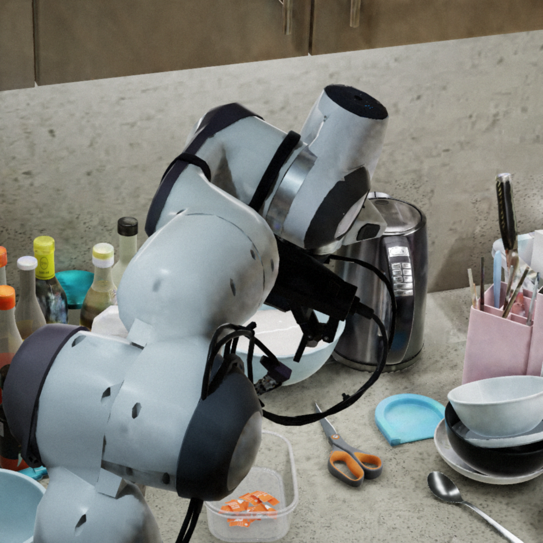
the bright blue tray located at (412, 421) range from camera (m): 2.5
the point at (498, 127) camera distance (m): 2.7
depth of the point at (79, 493) (m): 1.4
the point at (443, 539) distance from viewpoint (m): 2.3
distance camera to the point at (100, 129) (m): 2.5
spatial distance the bright blue tray located at (412, 421) to the point at (23, 208) (m): 0.7
